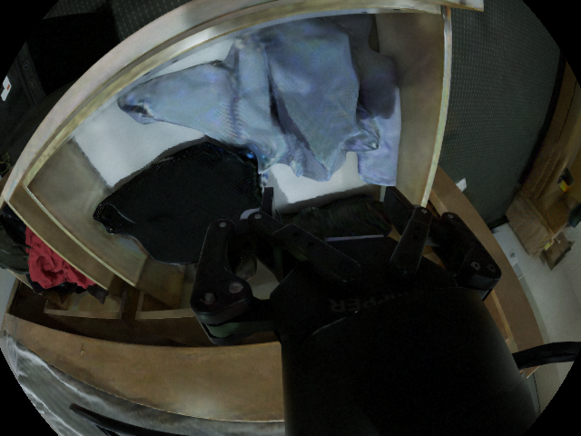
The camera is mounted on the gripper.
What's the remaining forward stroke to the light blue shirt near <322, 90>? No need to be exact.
12 cm
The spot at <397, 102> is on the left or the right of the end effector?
Right
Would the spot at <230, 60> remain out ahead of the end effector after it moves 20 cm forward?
No
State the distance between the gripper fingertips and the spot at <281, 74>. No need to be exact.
15 cm
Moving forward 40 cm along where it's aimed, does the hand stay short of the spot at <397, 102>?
No
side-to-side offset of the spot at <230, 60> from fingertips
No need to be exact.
10 cm left
